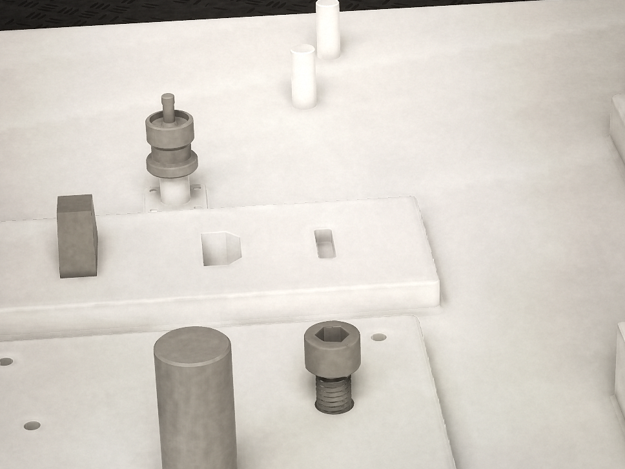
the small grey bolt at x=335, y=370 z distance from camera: 47.4 centimetres
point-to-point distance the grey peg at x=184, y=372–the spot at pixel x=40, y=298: 11.7 centimetres
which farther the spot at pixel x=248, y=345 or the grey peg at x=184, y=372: the spot at pixel x=248, y=345
